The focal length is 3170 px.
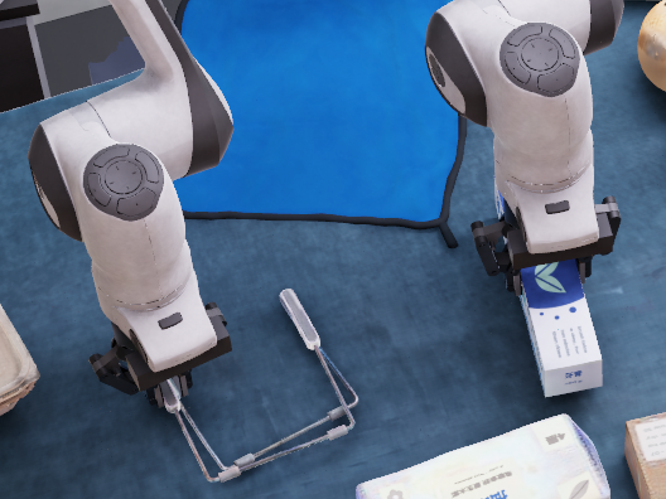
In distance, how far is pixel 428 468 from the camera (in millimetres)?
2806

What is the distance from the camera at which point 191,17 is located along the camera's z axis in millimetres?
3238

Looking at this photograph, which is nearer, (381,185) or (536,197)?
(536,197)

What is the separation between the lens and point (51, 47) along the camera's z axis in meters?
3.98

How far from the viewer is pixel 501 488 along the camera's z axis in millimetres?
2790

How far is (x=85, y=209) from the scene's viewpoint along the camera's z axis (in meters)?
2.69

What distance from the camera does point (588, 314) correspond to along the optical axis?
9.616 ft

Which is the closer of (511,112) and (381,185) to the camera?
(511,112)

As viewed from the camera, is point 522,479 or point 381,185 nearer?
point 522,479

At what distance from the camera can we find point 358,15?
10.574 feet

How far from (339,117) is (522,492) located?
51.8cm

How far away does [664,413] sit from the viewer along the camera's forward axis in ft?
9.42

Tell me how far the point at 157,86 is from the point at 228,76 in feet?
1.38

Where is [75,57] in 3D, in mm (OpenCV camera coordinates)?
(-323, -241, 3969)

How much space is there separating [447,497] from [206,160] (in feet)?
1.20

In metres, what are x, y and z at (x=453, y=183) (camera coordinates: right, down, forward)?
(0.118, -0.065, 3.097)

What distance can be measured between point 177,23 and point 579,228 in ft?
2.05

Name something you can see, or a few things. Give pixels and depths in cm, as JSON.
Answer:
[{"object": "wire stand", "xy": [308, 335], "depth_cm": 298.2}]
